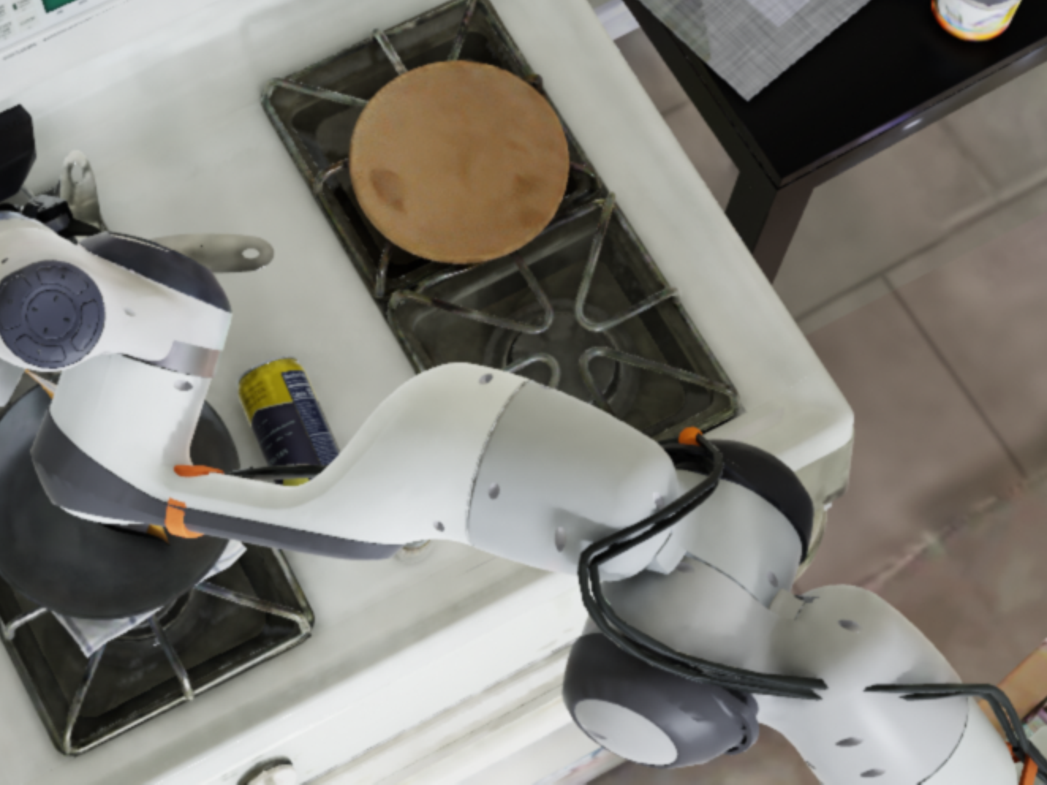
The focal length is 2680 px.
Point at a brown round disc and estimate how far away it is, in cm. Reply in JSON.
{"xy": [445, 185], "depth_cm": 219.6}
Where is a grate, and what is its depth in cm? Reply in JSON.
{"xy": [579, 304], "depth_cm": 216.1}
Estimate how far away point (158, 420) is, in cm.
173.5
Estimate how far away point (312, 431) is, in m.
2.095
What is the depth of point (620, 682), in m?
1.614
